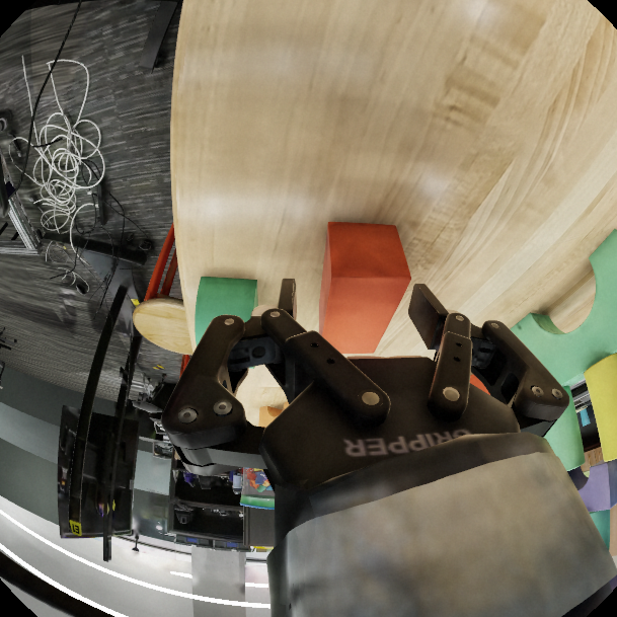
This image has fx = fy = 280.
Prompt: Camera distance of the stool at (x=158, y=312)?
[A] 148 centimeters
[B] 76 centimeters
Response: [B] 76 centimeters

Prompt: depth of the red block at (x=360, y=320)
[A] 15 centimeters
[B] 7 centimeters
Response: [A] 15 centimeters

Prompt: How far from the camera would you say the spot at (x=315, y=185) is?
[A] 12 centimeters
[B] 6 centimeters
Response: [A] 12 centimeters

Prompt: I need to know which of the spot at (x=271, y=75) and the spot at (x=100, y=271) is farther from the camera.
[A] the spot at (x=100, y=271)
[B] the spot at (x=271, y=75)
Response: [A] the spot at (x=100, y=271)

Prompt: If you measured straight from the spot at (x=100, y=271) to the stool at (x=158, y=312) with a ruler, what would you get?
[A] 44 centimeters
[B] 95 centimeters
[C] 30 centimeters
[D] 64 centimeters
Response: [B] 95 centimeters

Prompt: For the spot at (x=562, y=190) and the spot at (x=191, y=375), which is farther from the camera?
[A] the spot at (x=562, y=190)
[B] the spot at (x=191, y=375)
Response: [A] the spot at (x=562, y=190)

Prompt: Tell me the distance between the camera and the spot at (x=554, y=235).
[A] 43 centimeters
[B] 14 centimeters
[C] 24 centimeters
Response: [B] 14 centimeters

